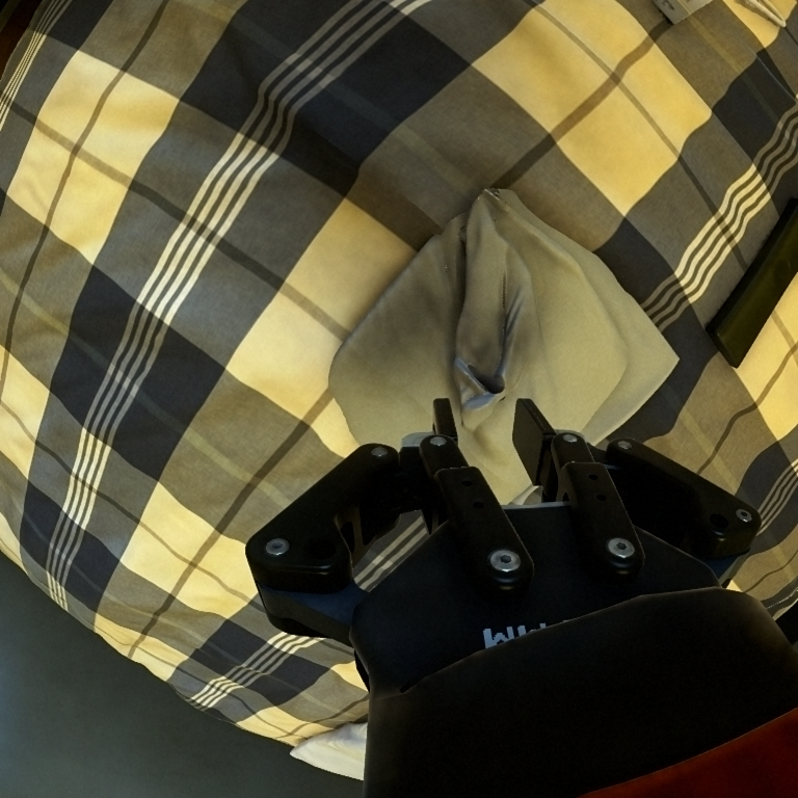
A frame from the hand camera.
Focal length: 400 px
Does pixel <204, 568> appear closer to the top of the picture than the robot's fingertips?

No.

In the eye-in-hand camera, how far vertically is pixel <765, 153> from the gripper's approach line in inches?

Just 7.9 inches up.

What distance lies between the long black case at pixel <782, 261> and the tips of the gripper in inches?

Distance is 13.8 inches.

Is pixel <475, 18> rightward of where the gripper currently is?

Yes.

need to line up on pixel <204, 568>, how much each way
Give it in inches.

10.0 inches to the left and 9.7 inches down in the tool frame.

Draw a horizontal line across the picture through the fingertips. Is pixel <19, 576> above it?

No.

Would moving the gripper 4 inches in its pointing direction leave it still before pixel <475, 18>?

Yes.

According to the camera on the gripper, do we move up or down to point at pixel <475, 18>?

It has to go up to point at pixel <475, 18>.

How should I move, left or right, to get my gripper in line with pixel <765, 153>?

I'm going with right.

